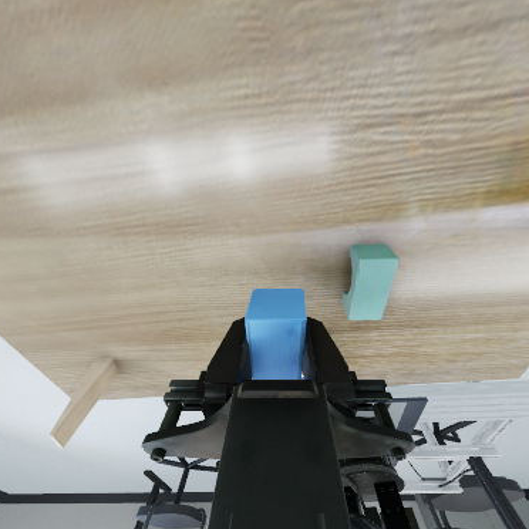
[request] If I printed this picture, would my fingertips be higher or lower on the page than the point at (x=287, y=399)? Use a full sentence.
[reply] In the picture, the fingertips appear higher than the point at (x=287, y=399).
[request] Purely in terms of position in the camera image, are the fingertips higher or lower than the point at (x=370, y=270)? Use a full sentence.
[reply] The fingertips are lower in the camera image.
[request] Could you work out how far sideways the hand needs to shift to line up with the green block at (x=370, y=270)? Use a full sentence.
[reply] For the fingers to line up with the green block at (x=370, y=270), the hand should shift 0.073 meters right.
